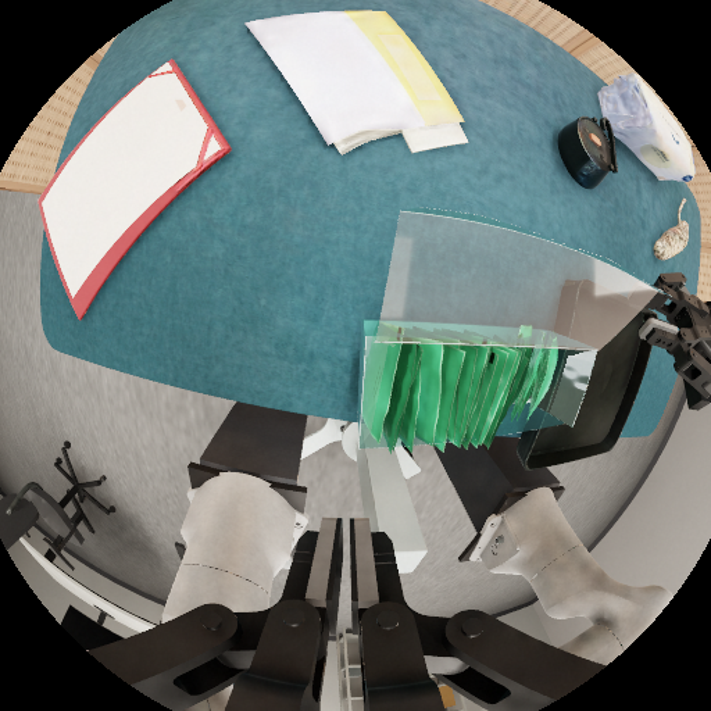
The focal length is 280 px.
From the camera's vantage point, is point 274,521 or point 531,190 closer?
point 531,190

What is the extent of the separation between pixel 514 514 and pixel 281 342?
0.466 metres

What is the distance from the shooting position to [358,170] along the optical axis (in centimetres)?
22.8

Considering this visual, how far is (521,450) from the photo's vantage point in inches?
13.10

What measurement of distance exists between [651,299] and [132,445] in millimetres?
1862

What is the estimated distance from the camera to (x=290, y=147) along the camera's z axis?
0.215 metres

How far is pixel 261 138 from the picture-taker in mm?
208

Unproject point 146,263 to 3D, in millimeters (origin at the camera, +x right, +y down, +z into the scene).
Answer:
(-235, -104, 235)

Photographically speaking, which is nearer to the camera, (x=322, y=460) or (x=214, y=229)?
(x=214, y=229)

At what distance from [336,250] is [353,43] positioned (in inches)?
10.43

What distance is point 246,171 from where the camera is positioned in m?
0.219

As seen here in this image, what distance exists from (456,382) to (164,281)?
0.310 metres

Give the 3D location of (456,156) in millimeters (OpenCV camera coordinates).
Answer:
(107, -212, 226)

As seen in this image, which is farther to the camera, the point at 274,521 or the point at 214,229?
the point at 274,521

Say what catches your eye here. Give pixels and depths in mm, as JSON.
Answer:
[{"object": "folder", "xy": [104, 213], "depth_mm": 201}, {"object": "green sachet", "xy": [389, 363], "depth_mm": 213}, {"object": "clear box", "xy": [477, 271], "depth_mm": 140}, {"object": "black cylinder", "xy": [578, 138], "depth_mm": 175}]

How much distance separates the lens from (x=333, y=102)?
7.63 inches

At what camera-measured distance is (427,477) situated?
1.270m

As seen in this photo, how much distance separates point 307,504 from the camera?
1276mm
